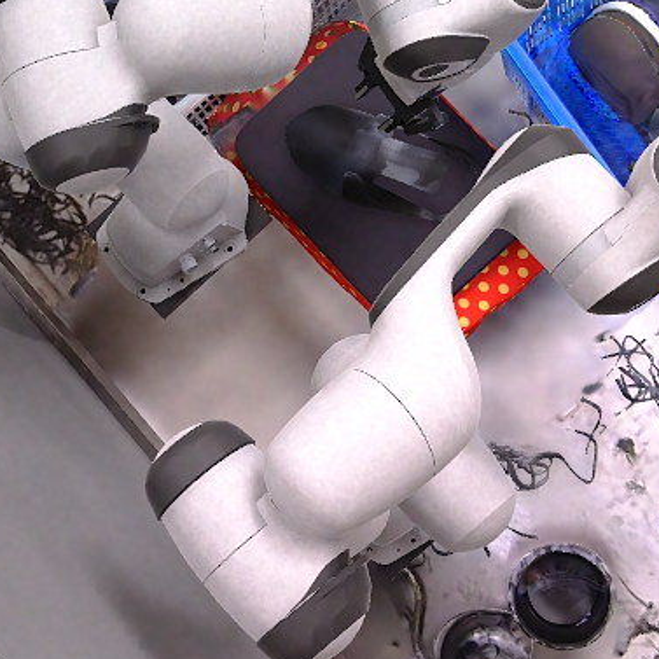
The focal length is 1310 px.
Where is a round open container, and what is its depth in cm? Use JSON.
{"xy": [546, 610], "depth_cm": 180.1}
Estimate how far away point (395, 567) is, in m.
1.663
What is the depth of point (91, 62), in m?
1.118
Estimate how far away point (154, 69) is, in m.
1.107
